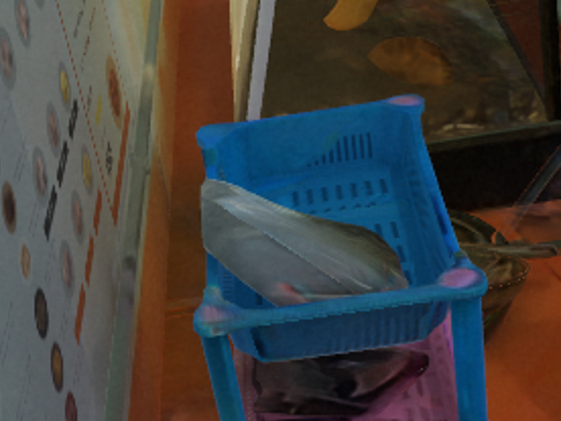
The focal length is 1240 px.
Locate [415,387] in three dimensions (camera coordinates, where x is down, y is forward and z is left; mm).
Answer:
(149, 1050, -113)

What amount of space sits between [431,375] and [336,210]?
162mm

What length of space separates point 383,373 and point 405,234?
119 millimetres

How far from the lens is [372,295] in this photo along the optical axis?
2.765 ft

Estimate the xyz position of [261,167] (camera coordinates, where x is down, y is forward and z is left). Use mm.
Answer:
(-38, 1107, 17)

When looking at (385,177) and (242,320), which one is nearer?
(242,320)

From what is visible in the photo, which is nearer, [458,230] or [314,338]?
[314,338]

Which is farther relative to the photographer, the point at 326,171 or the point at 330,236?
the point at 326,171

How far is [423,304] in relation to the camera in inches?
33.66

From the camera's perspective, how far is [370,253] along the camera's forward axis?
35.75 inches

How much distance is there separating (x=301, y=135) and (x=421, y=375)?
0.770 ft

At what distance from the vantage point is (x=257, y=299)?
3.131 feet

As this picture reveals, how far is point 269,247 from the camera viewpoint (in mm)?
878

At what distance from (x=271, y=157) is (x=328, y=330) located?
0.275 metres

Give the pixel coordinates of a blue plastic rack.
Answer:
[405,204]

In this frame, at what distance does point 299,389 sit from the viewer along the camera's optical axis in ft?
3.353

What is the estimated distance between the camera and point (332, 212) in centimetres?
104.9

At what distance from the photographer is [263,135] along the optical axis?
3.591 ft
